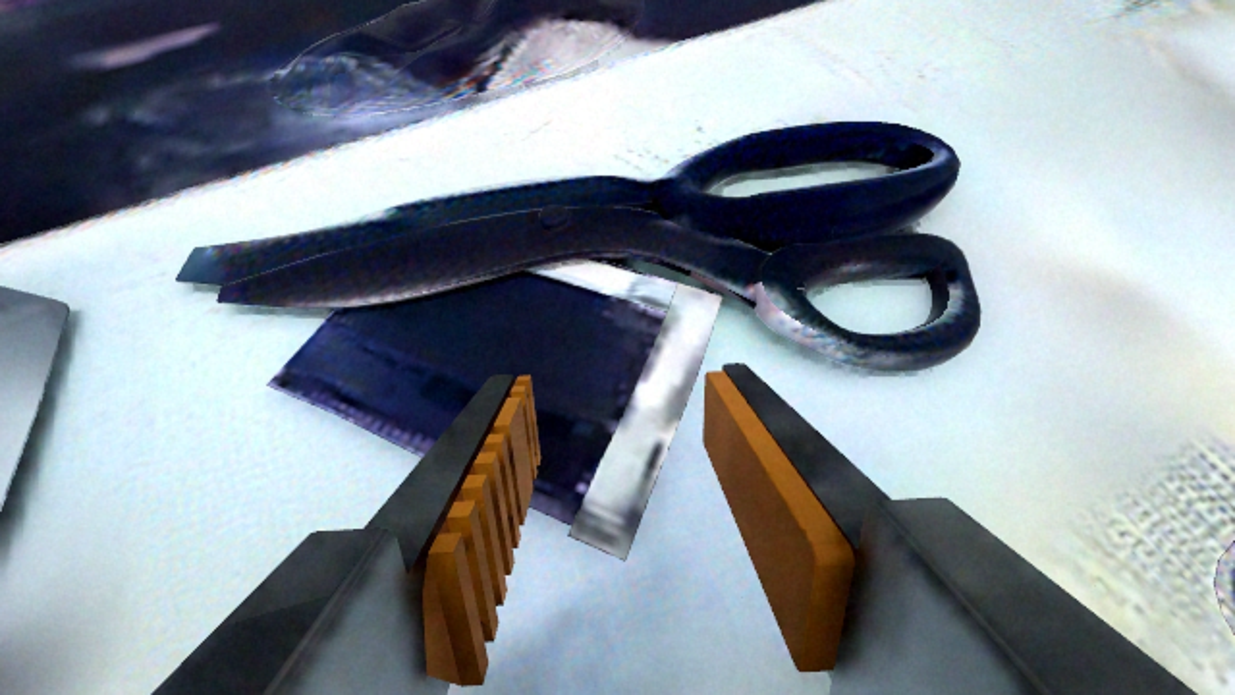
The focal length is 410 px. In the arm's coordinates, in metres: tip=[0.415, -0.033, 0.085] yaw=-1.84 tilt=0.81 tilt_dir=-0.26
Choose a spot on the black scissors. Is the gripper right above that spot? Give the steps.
Black scissors: pixel (761, 255)
Spot straight below the gripper: (622, 452)
Gap right in the image ≈ 0.043 m
Gap up in the image ≈ 0.053 m
Image right, in the arm's axes = (cos(yaw), sin(yaw)) = (cos(-1.84), sin(-1.84)) = (-0.266, -0.964)
Image up, in the arm's axes = (-sin(yaw), cos(yaw)) = (0.964, -0.266)
Move = gap right × image right + gap up × image up = 0.043 × (-0.266, -0.964) + 0.053 × (0.964, -0.266) = (0.040, -0.056) m
Goal = tip + move = (0.415, -0.033) + (0.040, -0.056) = (0.455, -0.089) m
Length of the move = √(0.040² + (-0.056)²) = 0.069 m
Lined up (within 0.02 m)? 0.069 ≥ 0.02, so no
